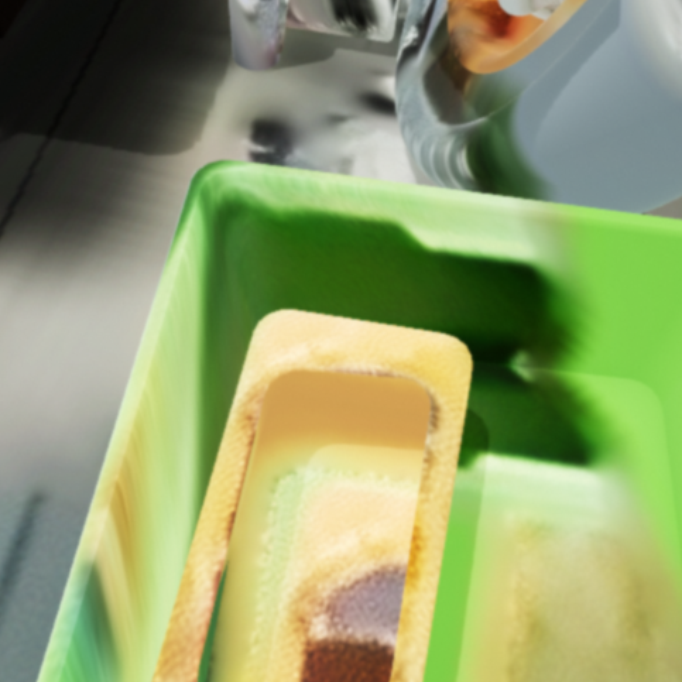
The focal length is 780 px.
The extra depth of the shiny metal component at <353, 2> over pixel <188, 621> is 28 cm.
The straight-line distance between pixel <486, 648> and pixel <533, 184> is 21 cm.
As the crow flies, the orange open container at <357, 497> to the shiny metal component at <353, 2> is 36 cm.
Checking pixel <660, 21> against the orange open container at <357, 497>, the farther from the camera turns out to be the orange open container at <357, 497>.
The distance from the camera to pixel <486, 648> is 34 cm.
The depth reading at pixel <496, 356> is 42 cm.
